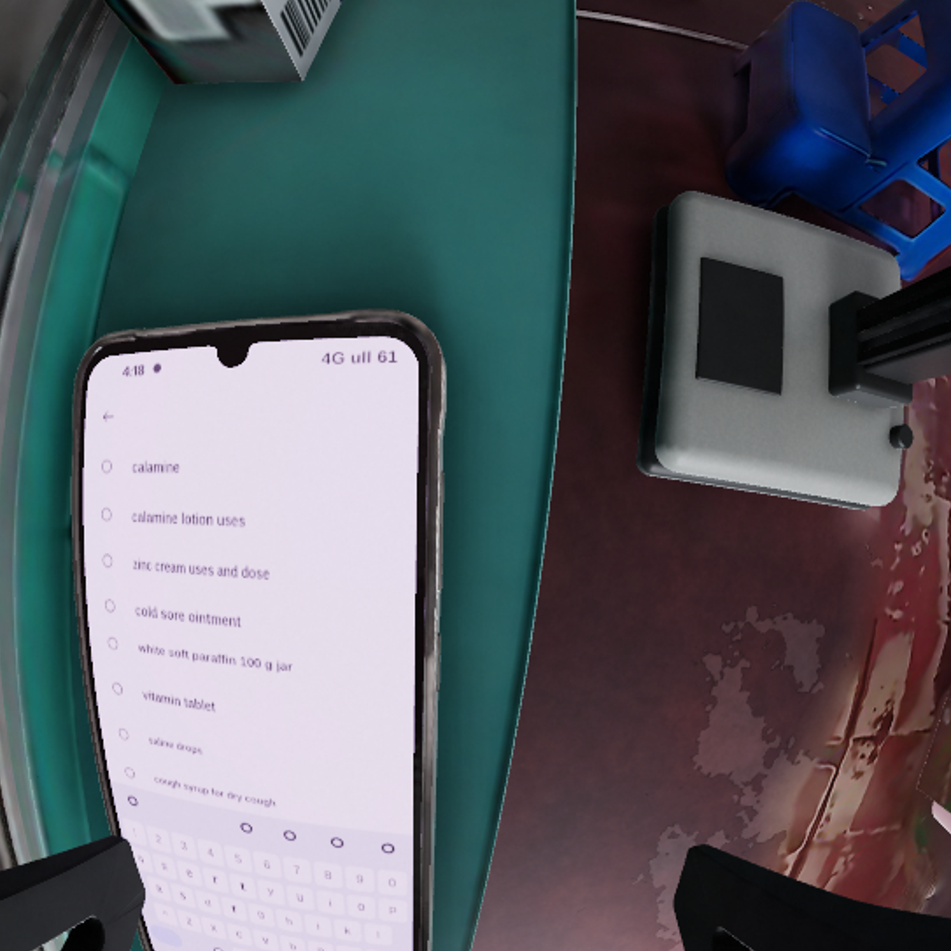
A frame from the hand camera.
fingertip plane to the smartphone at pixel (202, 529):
3.3 centimetres.
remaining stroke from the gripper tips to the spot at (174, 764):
3.0 centimetres.
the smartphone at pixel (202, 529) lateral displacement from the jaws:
3.8 centimetres to the left.
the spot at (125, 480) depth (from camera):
10.2 centimetres.
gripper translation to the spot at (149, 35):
6.0 centimetres to the left, 16.3 centimetres up and 3.3 centimetres forward.
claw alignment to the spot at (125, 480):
5.6 centimetres to the left and 6.1 centimetres up.
